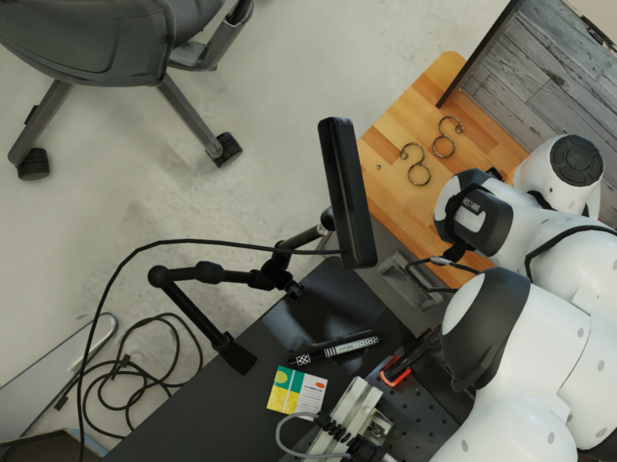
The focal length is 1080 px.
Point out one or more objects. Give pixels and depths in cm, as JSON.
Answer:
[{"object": "felt pen", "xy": [316, 357], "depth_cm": 145.4}, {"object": "metal hook", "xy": [457, 131], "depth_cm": 170.9}, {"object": "chair", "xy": [47, 37], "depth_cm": 169.4}, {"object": "square packet", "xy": [302, 399], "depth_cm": 145.1}]

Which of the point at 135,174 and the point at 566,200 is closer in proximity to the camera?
the point at 566,200

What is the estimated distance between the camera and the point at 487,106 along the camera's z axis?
1.705 metres

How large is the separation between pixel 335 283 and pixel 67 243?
88.0cm

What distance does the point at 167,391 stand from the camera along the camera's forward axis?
2.149 metres

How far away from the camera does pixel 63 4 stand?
1496 mm

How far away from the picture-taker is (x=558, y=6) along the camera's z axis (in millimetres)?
1338

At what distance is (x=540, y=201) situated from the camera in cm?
132.0

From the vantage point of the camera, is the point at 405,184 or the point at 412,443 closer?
the point at 412,443

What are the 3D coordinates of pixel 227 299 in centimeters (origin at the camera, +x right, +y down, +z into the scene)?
(-16.5, 13.9, 220.7)

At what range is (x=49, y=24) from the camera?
5.418ft

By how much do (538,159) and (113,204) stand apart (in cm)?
111.9

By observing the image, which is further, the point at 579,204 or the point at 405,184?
the point at 405,184

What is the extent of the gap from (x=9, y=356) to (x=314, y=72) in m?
0.860

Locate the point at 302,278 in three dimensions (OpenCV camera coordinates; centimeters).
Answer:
(-1.3, 9.7, 223.1)

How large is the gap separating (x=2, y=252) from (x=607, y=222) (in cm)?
118.5

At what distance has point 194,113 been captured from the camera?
2.157 m

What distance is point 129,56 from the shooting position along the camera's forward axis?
5.629 feet
